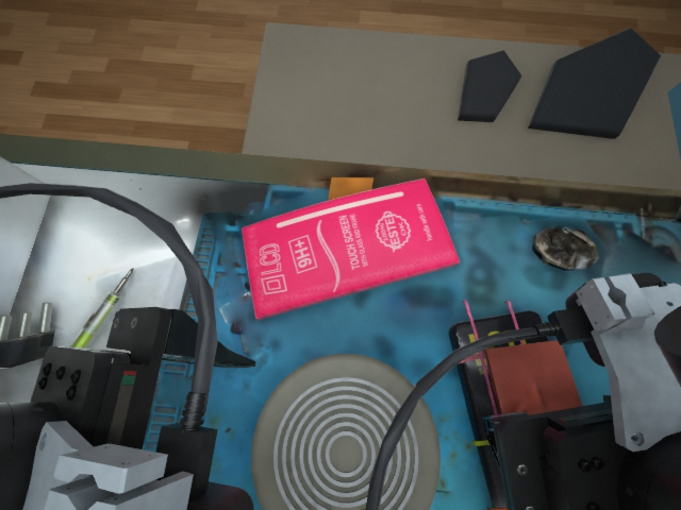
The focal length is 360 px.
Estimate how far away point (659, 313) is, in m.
0.174
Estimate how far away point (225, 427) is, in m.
0.285
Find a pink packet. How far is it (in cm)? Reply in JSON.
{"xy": [398, 217], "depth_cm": 31.6}
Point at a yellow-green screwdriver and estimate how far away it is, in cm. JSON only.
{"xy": [98, 313], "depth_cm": 30.0}
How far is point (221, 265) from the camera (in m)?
0.321
